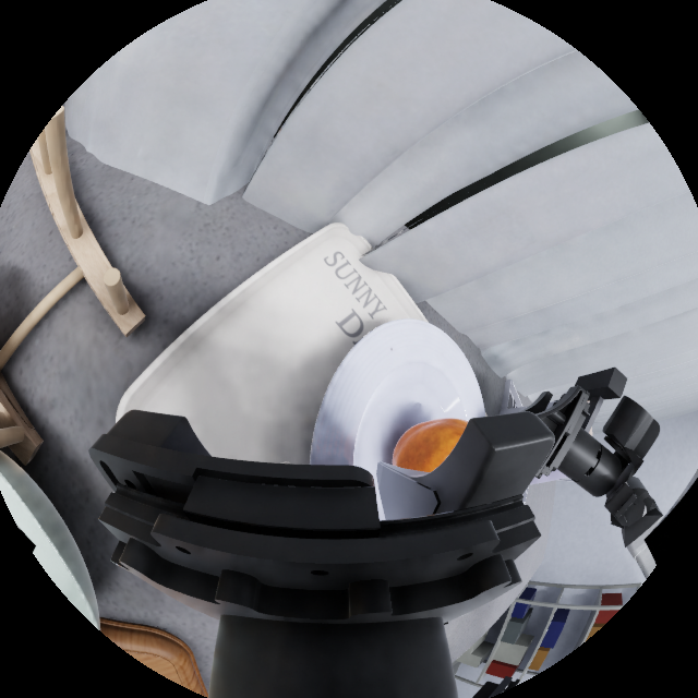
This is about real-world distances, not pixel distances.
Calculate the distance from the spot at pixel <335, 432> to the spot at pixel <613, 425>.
~12.4in
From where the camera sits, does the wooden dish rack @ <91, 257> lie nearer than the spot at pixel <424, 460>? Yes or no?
Yes.
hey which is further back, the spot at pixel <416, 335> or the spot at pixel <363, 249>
the spot at pixel <363, 249>
